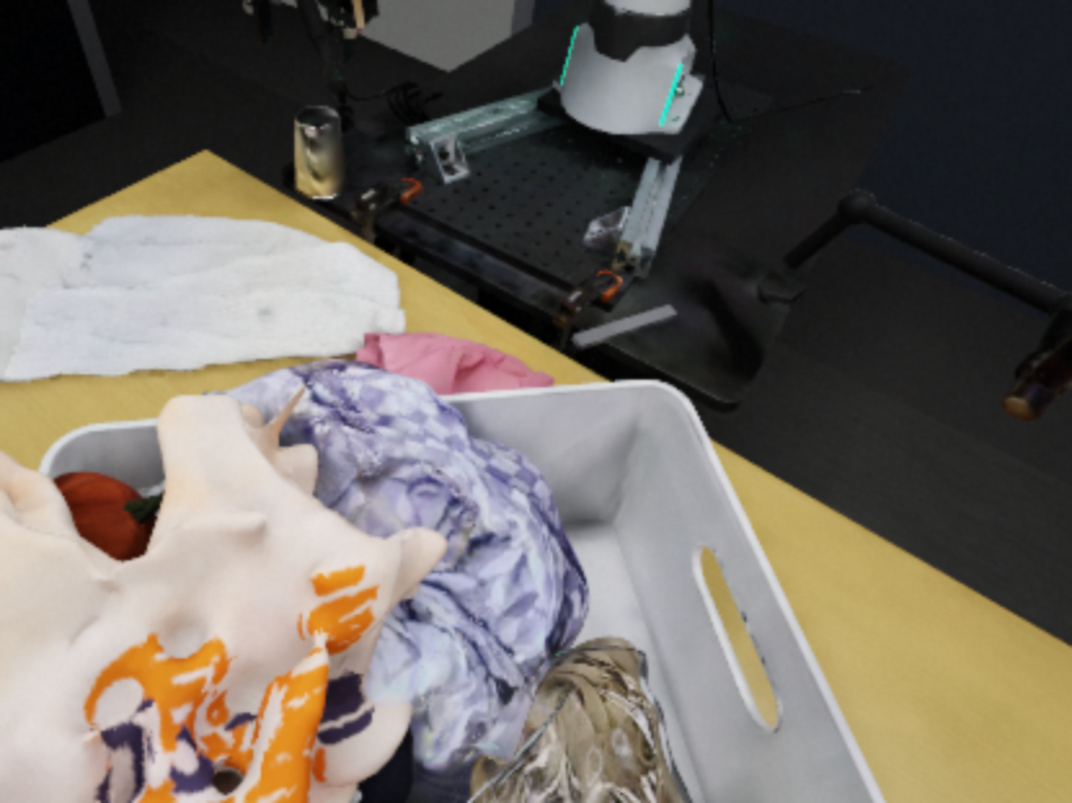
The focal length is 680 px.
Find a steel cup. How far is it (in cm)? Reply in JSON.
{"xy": [311, 161], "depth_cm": 78.4}
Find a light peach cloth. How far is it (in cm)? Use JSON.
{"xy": [120, 695], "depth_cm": 27.8}
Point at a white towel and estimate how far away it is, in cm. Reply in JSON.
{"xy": [148, 316], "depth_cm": 65.7}
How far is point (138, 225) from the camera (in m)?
0.737
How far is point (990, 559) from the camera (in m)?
1.390
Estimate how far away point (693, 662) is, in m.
0.433
